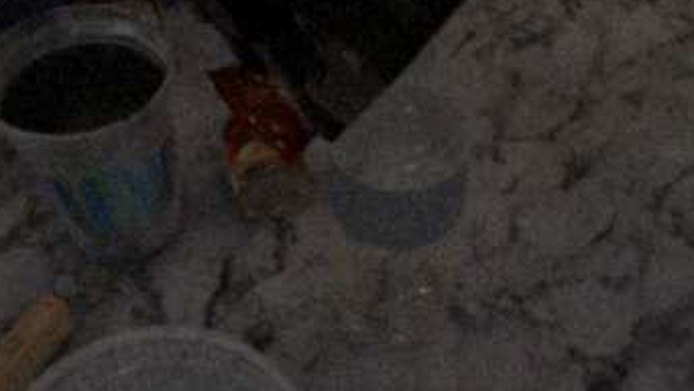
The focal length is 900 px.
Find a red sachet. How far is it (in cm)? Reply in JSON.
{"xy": [267, 119], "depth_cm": 25.6}
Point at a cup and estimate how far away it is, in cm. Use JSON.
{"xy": [94, 137], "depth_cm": 42.2}
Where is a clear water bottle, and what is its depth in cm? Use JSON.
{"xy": [412, 247], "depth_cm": 40.4}
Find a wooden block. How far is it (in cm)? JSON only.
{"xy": [13, 369], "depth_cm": 45.8}
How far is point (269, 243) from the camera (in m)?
0.53
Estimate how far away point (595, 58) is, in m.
0.61
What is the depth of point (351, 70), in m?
0.17
